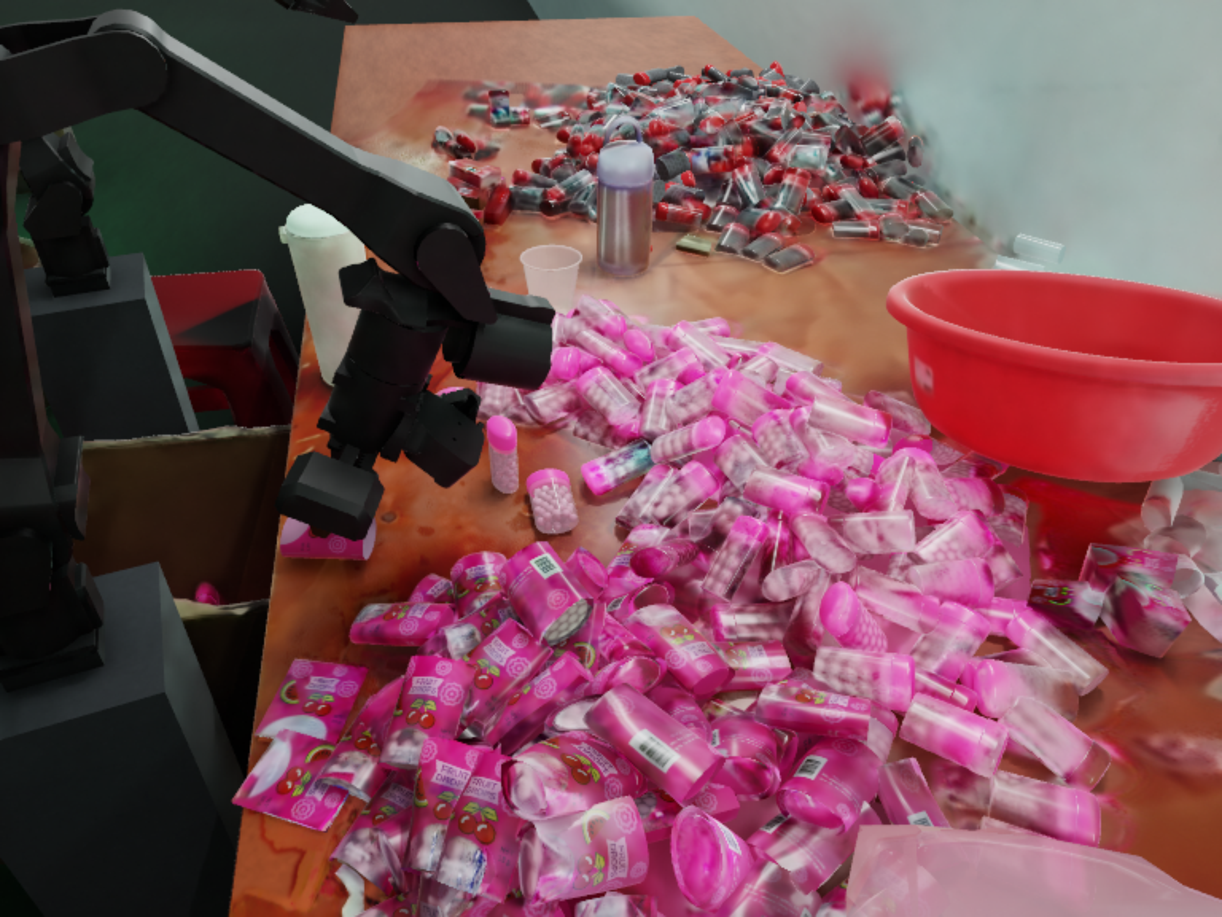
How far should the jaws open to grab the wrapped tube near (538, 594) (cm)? About 4.3 cm, judging by the image.
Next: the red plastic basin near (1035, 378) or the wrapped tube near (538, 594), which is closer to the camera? I'd say the wrapped tube.
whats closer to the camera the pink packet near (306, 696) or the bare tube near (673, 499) The pink packet sits closer.
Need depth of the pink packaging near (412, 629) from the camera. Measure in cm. About 62.1 cm from the camera.
